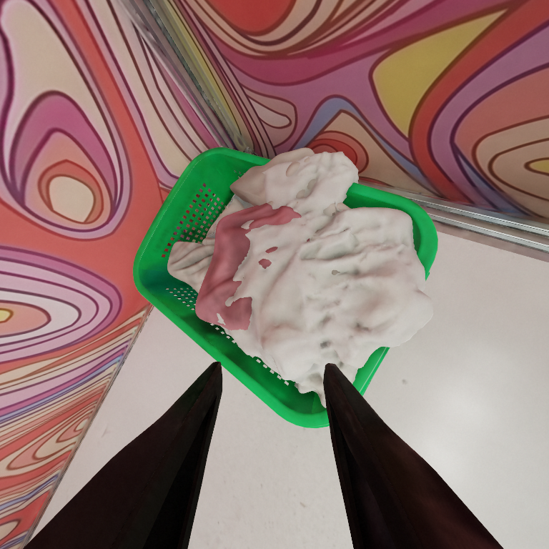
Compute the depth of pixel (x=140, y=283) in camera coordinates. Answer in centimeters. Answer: Roughly 29.7 centimeters.
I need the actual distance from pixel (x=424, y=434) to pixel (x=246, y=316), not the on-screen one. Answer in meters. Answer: About 0.264 meters, straight-line.
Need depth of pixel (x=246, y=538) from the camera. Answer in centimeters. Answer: 27.3 centimeters, roughly.
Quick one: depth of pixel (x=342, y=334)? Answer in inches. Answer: I'd say 6.5 inches.
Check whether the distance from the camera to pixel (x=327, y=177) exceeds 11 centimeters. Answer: yes
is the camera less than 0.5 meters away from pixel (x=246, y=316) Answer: yes
